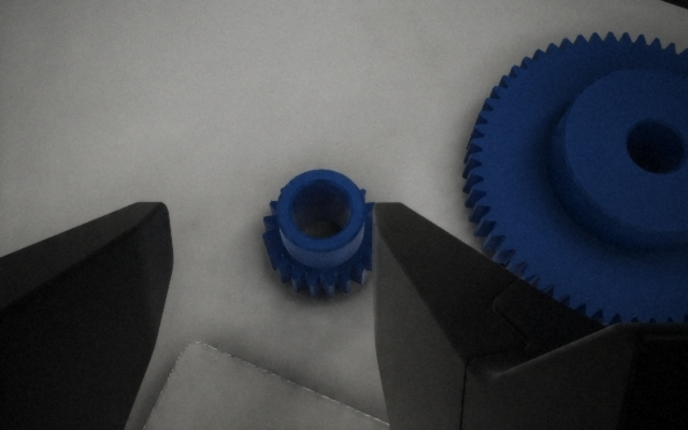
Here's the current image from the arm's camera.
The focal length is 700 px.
What do the fingertips have to move, sideways, up/down and forward/back, to reach the point at (582,282)? I need it in cm.
5.4 right / 1.9 down / 1.9 forward

How far to the left or right of where the gripper is pointing is the small blue gear at (337,192)? I need it in cm.
0.9 right

How far must the end effector move forward until its tips are level with the small blue gear at (337,192)? I need it in cm.
2.4

